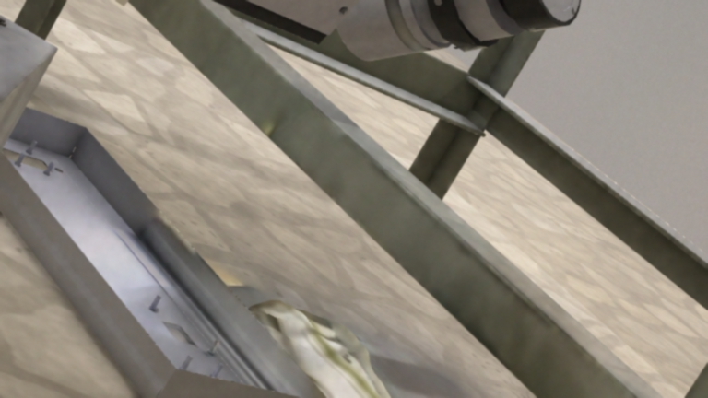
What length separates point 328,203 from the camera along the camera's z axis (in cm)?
168.7

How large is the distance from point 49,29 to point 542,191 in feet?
3.803

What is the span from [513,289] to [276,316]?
0.227 m

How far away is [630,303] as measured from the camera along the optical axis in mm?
2089

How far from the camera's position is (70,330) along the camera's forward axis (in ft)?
3.367

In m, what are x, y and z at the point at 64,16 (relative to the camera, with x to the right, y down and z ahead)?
(-0.306, -0.193, 1.784)

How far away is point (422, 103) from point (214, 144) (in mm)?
232

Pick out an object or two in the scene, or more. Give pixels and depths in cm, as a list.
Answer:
- metal channel (62, 219): 119.2 cm

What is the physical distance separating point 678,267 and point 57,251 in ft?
2.322

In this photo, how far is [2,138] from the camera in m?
0.689

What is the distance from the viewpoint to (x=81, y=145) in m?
1.328

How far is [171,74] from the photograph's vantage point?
71.59 inches

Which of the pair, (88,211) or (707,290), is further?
(707,290)

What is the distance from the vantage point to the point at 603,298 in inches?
79.62

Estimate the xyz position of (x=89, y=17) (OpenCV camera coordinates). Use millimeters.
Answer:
(-289, -199, 1847)

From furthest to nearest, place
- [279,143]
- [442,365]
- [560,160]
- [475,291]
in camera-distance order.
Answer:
[560,160] > [442,365] > [279,143] > [475,291]

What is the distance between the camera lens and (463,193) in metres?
2.134

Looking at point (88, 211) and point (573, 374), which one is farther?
point (88, 211)
